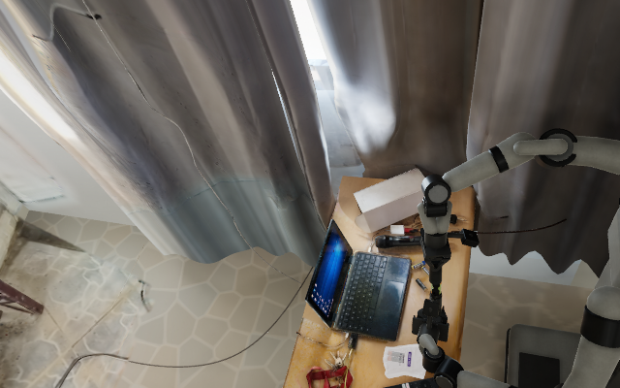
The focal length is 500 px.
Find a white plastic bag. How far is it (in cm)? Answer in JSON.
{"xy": [406, 362], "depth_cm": 153.4}
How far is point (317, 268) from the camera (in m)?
1.57
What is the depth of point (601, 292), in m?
1.03
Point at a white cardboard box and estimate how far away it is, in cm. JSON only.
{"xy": [376, 210], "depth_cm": 180.5}
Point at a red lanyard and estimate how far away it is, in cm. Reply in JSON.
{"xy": [326, 374], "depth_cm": 157.8}
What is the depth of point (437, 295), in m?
1.45
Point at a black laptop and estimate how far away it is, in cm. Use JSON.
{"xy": [371, 299], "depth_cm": 168.3}
